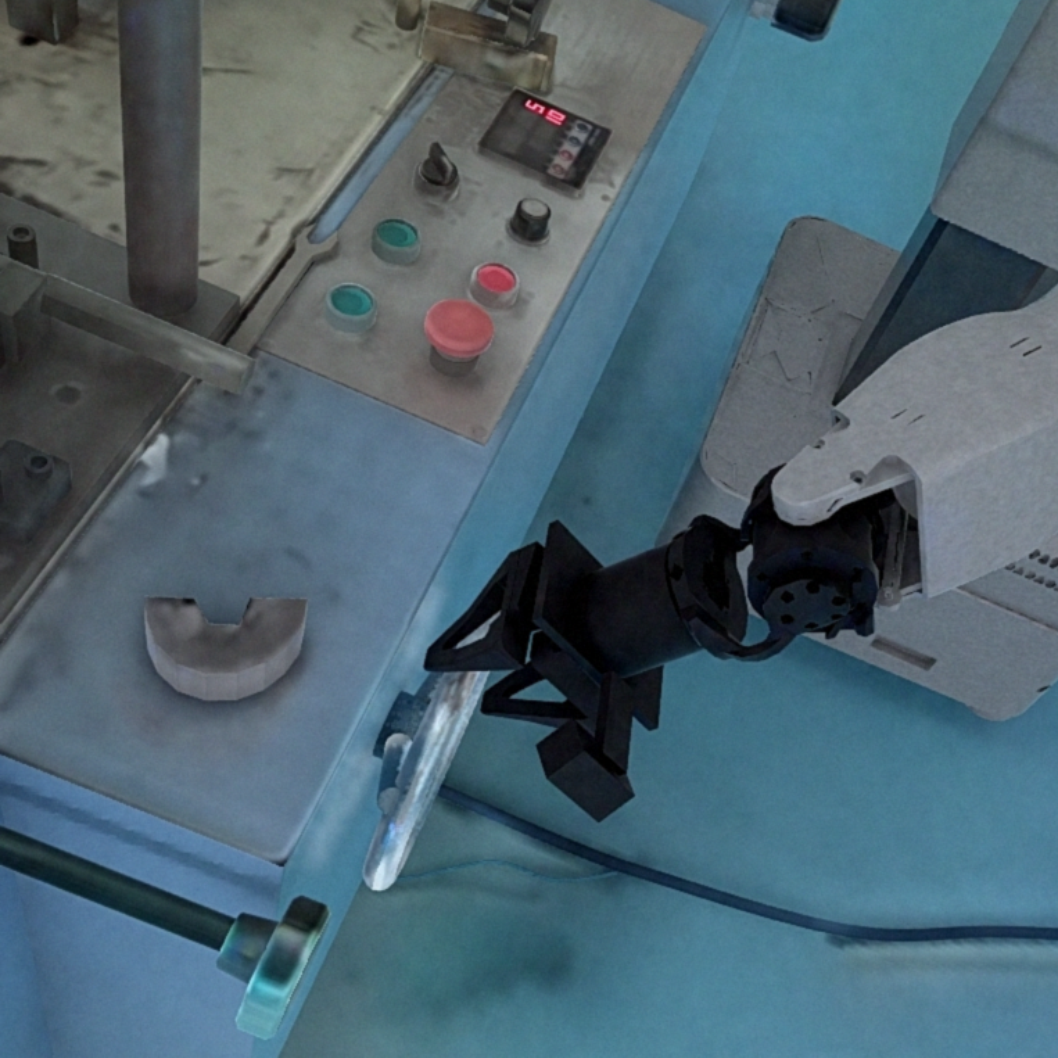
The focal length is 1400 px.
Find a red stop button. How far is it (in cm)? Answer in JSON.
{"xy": [462, 326], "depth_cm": 80.6}
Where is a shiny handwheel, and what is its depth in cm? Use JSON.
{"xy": [408, 745], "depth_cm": 80.3}
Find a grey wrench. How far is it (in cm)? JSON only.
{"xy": [287, 286], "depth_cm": 82.3}
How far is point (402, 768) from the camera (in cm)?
74.9
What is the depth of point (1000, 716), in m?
1.675
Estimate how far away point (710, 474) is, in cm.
150.9
